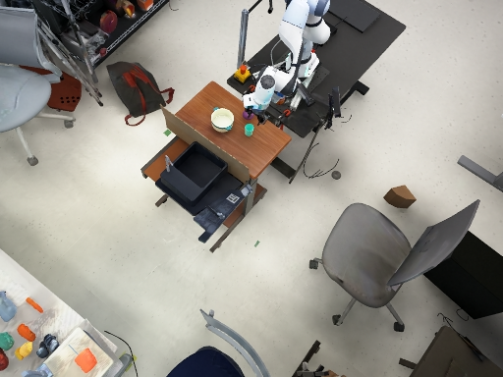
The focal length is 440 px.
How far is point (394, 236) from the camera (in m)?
2.58
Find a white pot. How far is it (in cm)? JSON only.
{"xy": [218, 120], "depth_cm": 249.9}
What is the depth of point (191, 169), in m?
2.46
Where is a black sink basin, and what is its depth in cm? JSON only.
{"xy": [197, 164], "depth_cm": 247.1}
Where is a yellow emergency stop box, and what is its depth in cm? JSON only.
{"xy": [241, 79], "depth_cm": 263.8}
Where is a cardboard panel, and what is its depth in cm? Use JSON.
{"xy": [171, 119], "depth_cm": 239.9}
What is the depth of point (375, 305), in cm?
241.0
